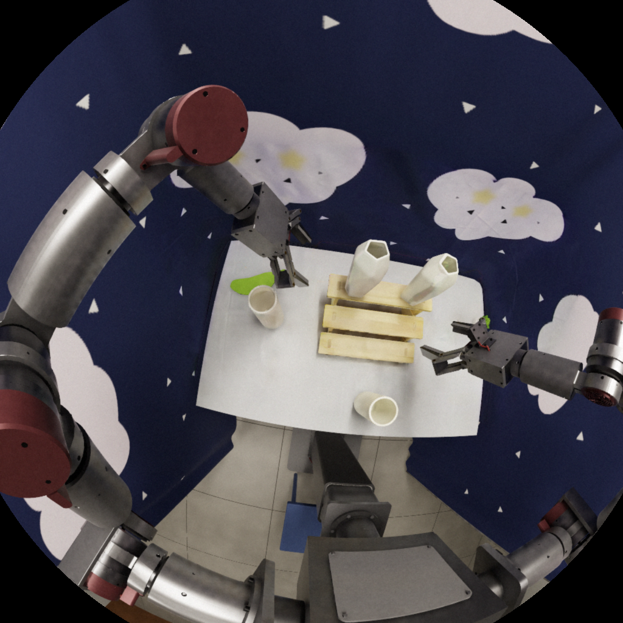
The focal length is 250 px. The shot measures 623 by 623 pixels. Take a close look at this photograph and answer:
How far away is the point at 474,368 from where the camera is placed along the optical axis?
0.335m

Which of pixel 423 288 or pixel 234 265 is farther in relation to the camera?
pixel 234 265

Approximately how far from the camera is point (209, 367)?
75.8cm

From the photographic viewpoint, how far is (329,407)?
74.0 centimetres

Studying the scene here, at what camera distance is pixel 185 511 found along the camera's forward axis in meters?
1.193

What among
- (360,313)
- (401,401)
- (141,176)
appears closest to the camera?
(141,176)

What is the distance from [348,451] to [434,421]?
428 millimetres

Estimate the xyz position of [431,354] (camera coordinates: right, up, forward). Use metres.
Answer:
(0.224, -0.080, 0.424)

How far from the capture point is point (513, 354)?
27.5cm

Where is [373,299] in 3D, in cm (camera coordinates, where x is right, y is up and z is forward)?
(16.7, 3.3, 65.3)

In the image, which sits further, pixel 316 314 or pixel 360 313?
pixel 316 314

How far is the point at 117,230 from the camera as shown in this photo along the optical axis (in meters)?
0.138

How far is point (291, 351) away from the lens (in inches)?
30.73

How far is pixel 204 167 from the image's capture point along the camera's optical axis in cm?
21.0

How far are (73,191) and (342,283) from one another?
61.3 centimetres

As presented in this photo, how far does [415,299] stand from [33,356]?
2.245ft

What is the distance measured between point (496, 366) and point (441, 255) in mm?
266
